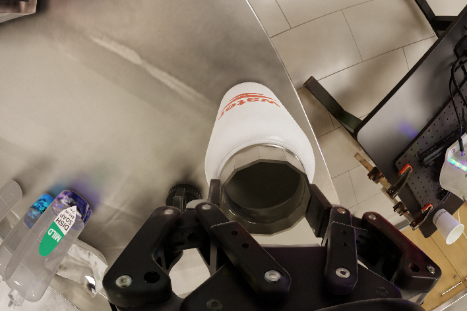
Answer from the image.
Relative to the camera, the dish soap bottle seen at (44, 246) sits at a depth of 30.9 centimetres.
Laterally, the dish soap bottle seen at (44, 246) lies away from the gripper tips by 34.1 centimetres left.
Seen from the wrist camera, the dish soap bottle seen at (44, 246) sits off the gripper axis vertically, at 14.5 centimetres down.
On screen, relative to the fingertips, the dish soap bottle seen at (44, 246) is lower.
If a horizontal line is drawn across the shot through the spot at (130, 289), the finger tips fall above it.
